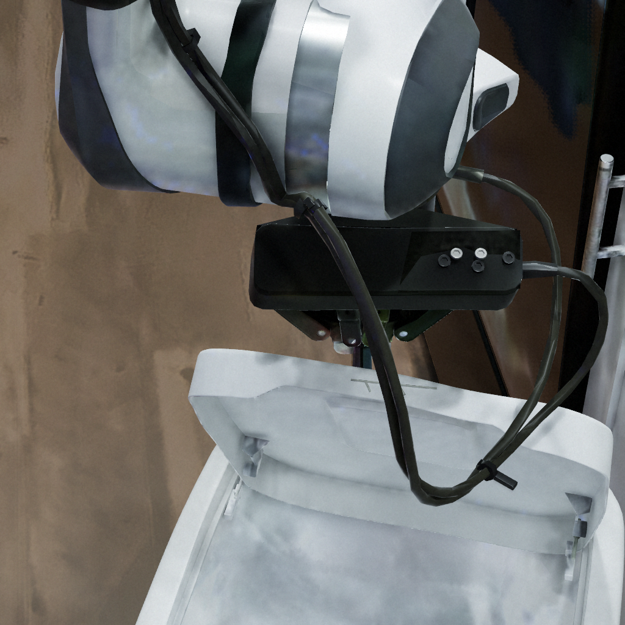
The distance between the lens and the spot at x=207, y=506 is 110.5 cm.
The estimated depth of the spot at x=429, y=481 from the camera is 114.4 cm.
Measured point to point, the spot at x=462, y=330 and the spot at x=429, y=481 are 71.0 cm apart.
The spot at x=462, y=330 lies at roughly 184.0 cm from the camera.
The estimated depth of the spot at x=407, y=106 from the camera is 63.6 cm.
